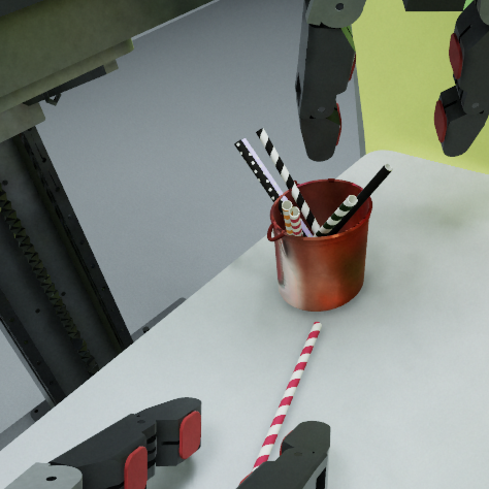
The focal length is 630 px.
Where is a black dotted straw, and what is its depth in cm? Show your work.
Location: (249, 160)
Edge pixels: (237, 141), (276, 199)
Apparent size = sqrt((276 - 237)^2 + (199 - 141)^2) = 70 px
True size: about 7.0 cm
Depth = focal length * true size / apparent size = 630 * 7.0 / 70 = 63.0 cm
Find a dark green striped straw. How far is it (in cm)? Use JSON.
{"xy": [332, 219], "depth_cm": 57.4}
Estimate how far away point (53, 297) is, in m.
0.81
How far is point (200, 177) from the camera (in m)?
2.34
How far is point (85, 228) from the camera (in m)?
2.19
